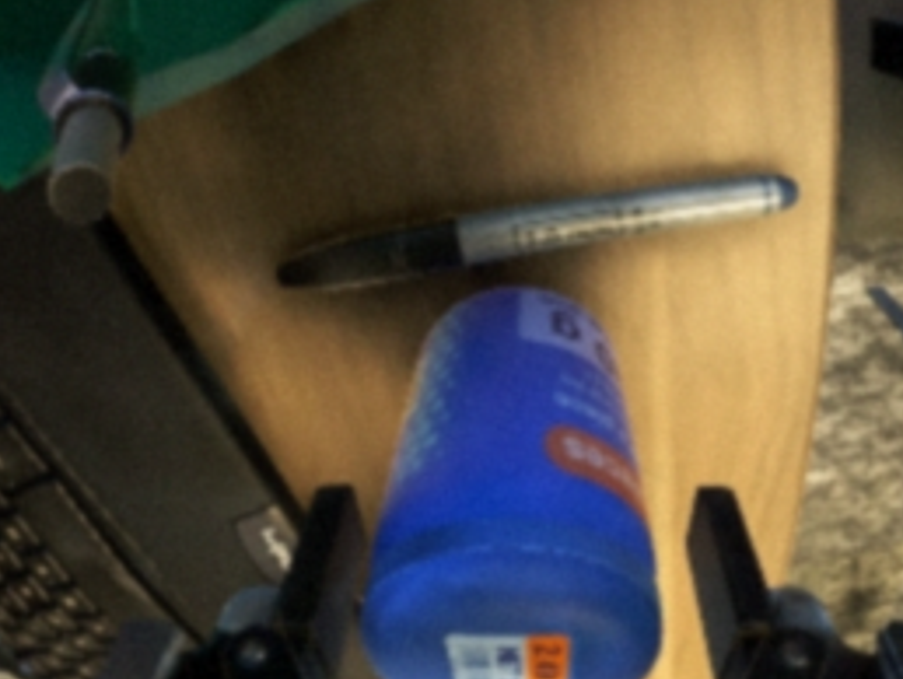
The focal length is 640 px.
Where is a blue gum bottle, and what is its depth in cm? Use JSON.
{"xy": [523, 635], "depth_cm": 9.4}
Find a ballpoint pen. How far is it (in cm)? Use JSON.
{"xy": [71, 99], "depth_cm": 4.5}
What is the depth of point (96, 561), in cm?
18.7
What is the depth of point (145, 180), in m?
0.154
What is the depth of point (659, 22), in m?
0.136
